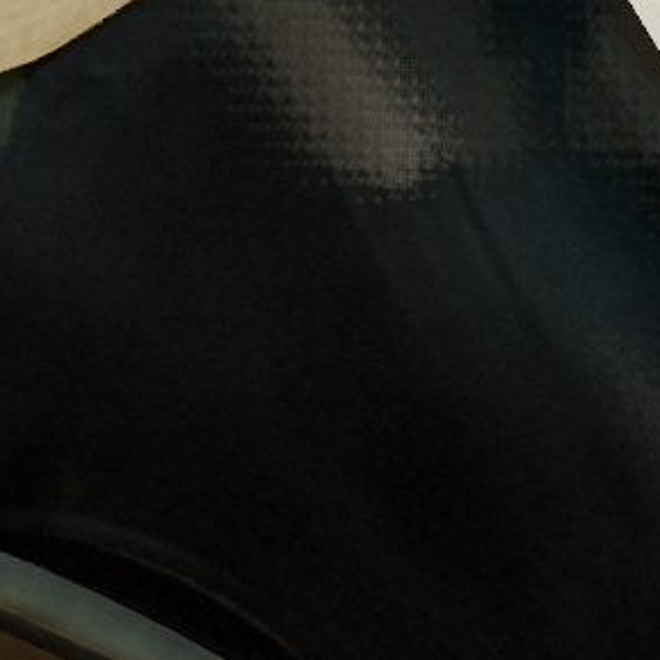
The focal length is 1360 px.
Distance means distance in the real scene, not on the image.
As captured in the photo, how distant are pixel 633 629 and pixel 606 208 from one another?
8.9cm

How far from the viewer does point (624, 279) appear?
10.47 inches

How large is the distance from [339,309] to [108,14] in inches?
2.84

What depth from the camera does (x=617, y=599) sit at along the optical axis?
28.0 cm

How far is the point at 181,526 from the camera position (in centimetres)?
29.1

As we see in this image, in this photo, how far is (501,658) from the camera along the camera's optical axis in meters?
0.287

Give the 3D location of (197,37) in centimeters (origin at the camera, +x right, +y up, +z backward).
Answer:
(-2.5, 5.7, -26.9)

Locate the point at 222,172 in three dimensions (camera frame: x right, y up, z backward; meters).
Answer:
(-0.021, 0.031, -0.274)

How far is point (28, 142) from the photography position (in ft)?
0.913

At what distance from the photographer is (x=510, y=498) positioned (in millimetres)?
279

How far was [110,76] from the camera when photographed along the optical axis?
0.273m

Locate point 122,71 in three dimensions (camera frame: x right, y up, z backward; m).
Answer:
(-0.040, 0.050, -0.272)

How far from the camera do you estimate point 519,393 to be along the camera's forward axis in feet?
0.899

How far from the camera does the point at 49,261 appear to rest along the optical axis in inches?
11.14
